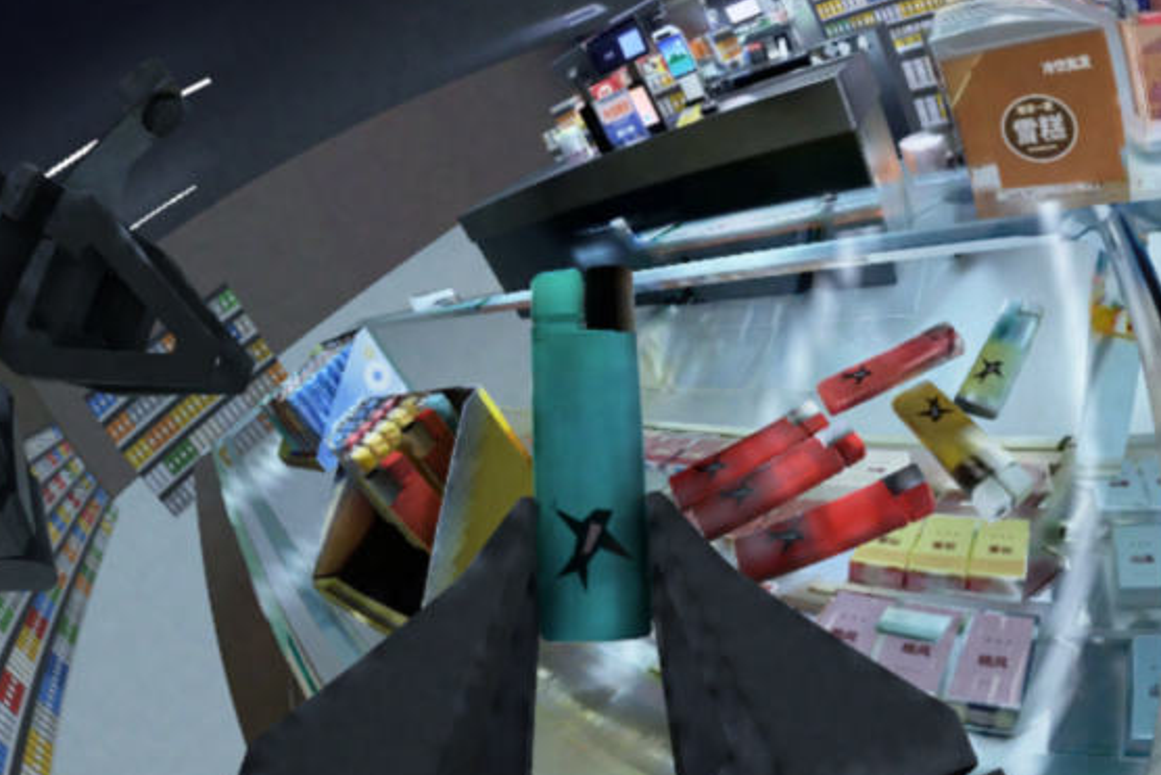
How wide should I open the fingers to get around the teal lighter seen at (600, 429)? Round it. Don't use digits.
Two centimetres
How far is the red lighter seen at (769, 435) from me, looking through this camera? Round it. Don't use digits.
Twenty-three centimetres
